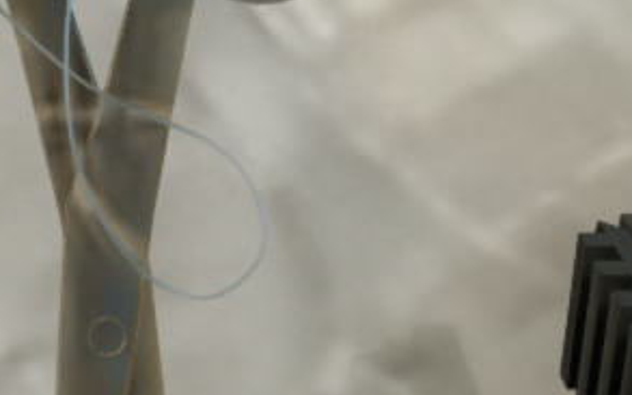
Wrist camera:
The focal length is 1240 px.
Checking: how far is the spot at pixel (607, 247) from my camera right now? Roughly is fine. 4 in
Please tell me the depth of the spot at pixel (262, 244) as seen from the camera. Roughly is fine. 4 in
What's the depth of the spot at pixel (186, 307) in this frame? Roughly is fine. 4 in
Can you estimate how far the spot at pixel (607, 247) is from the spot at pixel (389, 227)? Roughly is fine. 1 in
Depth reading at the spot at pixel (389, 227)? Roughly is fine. 4 in
